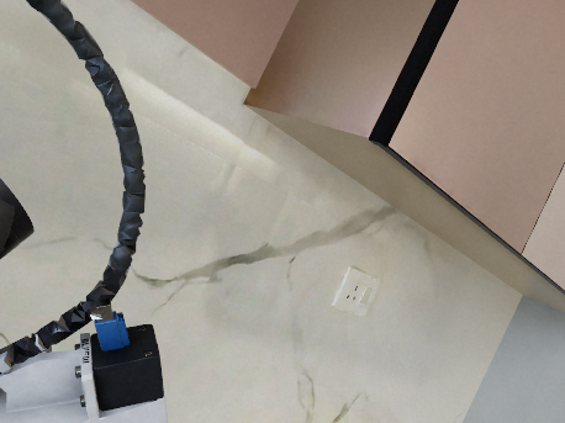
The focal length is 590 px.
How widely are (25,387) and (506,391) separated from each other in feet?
5.68

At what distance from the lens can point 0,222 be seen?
0.811 ft

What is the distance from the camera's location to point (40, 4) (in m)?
0.24

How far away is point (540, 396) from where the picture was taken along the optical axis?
1.67 metres

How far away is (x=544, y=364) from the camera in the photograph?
1696 mm

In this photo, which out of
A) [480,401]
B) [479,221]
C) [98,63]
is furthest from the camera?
[480,401]

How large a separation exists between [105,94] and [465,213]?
2.461ft

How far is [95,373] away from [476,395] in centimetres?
174.7

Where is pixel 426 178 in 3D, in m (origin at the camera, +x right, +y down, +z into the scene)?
(0.195, -0.045, 0.796)

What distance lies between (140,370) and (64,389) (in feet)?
0.12

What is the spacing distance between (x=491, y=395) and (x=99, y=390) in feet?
5.67

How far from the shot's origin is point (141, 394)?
0.886ft

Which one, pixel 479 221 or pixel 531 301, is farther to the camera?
pixel 531 301

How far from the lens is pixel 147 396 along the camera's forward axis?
0.27 m

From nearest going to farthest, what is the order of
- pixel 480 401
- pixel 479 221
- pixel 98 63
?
pixel 98 63 < pixel 479 221 < pixel 480 401

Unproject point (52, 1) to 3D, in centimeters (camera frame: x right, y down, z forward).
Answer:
(-9.3, -8.5, 24.0)

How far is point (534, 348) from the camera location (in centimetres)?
172.9

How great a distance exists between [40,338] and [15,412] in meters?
0.04

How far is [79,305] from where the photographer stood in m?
0.27

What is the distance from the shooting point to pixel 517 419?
1.69 m

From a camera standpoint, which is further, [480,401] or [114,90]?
[480,401]

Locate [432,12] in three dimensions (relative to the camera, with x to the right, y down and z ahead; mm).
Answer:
(186, -247, 730)

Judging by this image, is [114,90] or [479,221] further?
[479,221]
